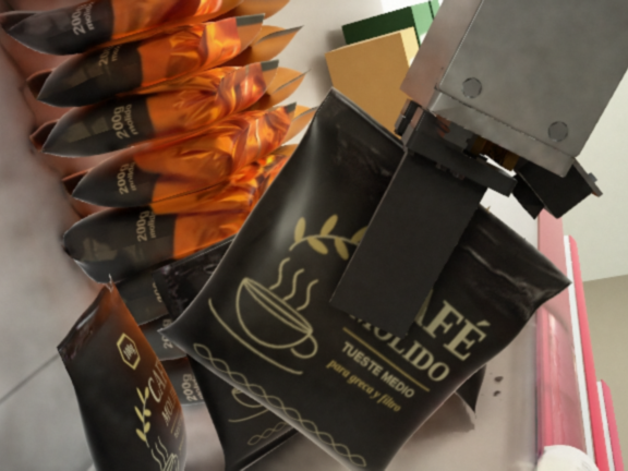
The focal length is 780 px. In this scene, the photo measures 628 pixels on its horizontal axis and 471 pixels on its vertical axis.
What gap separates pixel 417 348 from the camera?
292 millimetres

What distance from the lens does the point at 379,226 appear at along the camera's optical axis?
0.900 feet

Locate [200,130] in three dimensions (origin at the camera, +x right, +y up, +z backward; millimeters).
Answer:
(-77, 71, -527)

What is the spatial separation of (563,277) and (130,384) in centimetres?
21.5

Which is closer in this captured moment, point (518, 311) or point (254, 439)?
point (518, 311)

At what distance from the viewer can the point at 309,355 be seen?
0.959 feet

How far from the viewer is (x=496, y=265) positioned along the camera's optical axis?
0.296 meters

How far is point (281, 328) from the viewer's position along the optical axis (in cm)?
29.1

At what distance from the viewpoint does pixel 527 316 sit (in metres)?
0.297

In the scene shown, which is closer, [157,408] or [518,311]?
[518,311]

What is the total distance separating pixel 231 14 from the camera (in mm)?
592

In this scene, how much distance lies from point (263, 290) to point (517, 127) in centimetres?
11.9

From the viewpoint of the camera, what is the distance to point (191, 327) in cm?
29.9

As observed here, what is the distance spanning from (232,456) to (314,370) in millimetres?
172

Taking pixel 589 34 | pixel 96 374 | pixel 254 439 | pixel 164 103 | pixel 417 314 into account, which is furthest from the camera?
pixel 164 103

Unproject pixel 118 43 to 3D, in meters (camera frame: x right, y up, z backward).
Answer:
(-0.126, 0.124, -0.502)

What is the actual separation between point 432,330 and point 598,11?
0.133 m
